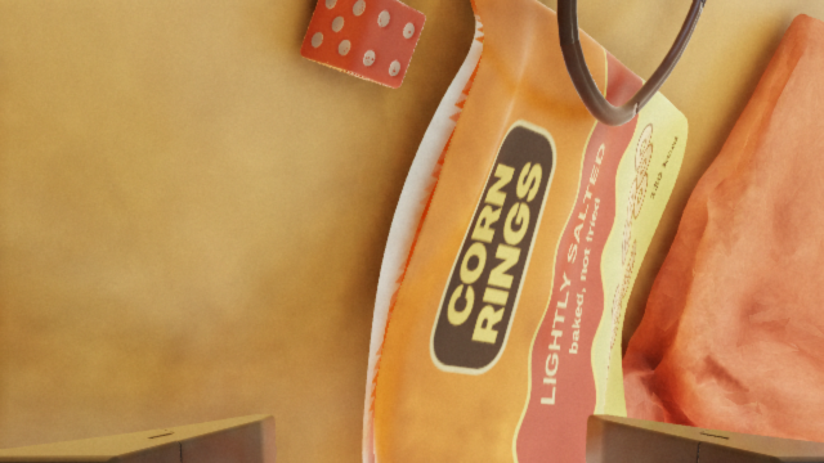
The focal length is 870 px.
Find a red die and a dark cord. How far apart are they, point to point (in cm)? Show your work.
Red die: pixel (341, 45), depth ≈ 15.6 cm
Dark cord: pixel (573, 44), depth ≈ 17.5 cm
Gap in the image plane ≈ 4.5 cm
Depth gap = 17.5 - 15.6 = 1.9 cm
Distance = sqrt(gap in the image plane^2 + depth gap^2) = sqrt(4.5^2 + 1.9^2) = 4.9 cm
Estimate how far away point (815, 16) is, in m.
0.350
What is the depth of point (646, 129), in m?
0.247
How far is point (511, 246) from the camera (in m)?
0.205
